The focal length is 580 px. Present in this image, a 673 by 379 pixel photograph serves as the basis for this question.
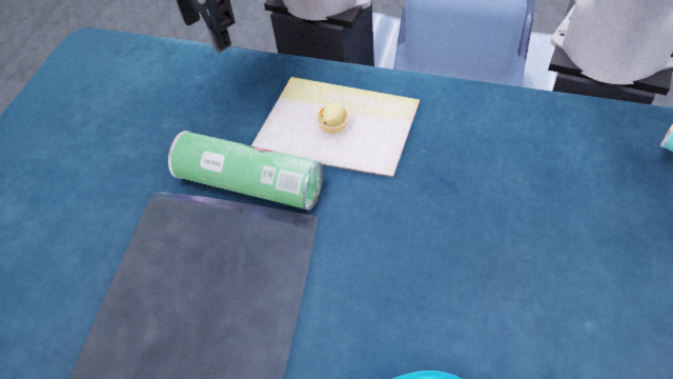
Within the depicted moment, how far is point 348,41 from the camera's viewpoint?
3.415 feet

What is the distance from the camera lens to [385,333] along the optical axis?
2.180ft

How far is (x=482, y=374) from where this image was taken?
0.628m

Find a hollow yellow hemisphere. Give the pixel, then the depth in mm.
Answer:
(326,128), 829 mm

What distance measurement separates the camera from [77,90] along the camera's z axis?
0.955m

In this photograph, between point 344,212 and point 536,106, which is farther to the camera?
point 536,106

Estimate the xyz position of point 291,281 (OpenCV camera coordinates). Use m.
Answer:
(-0.055, 0.113, 0.711)

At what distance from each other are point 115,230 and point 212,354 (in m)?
0.238

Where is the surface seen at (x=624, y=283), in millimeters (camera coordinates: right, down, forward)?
(337, 110, 677)

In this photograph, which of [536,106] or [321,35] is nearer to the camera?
[536,106]

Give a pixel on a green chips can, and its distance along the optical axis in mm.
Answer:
[276, 180], 736 mm

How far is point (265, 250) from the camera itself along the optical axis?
741 millimetres

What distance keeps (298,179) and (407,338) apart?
234mm

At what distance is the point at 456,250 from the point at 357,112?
0.884 ft

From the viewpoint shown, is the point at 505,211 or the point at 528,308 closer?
the point at 528,308

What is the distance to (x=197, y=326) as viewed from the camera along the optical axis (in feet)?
2.248

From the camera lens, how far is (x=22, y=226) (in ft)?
2.613

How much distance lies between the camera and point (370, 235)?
0.744 m

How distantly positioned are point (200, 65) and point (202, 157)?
266mm
